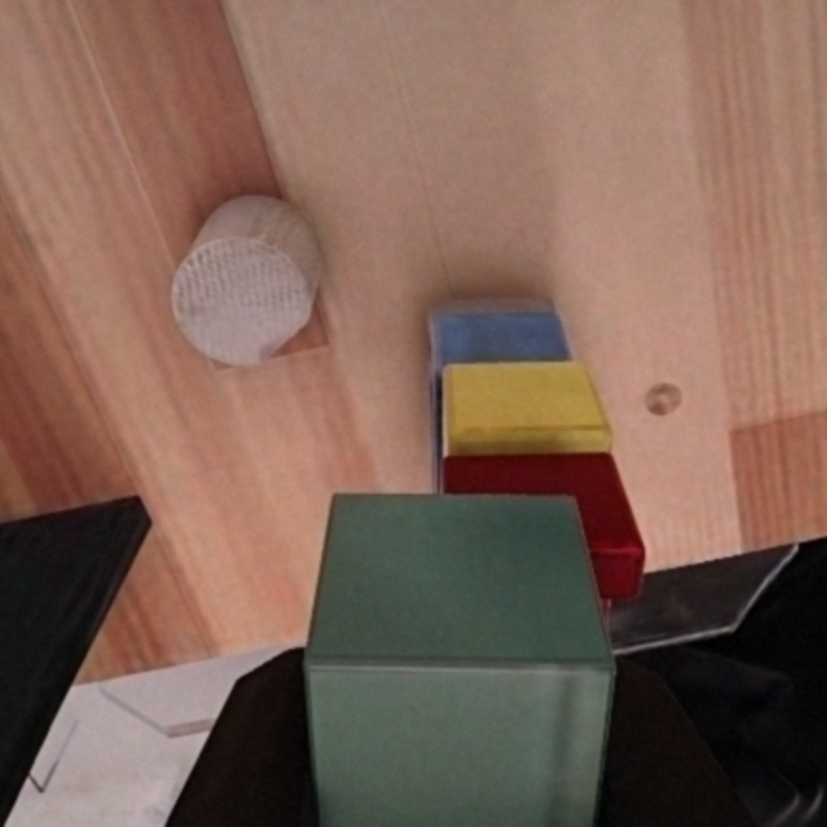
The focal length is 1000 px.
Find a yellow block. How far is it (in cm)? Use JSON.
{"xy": [469, 399], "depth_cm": 18.0}
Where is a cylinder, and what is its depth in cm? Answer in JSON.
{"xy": [255, 284], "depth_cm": 20.2}
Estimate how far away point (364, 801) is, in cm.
9.9
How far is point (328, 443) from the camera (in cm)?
25.4
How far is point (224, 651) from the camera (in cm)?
28.7
